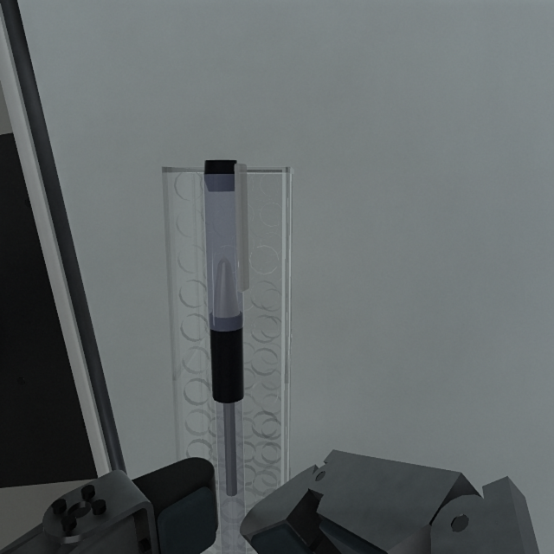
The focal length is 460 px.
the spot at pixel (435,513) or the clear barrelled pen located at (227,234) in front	the spot at pixel (435,513)
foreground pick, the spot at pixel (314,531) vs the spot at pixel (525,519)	the spot at pixel (525,519)
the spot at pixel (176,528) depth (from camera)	5.4 inches
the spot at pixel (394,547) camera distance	3.7 inches
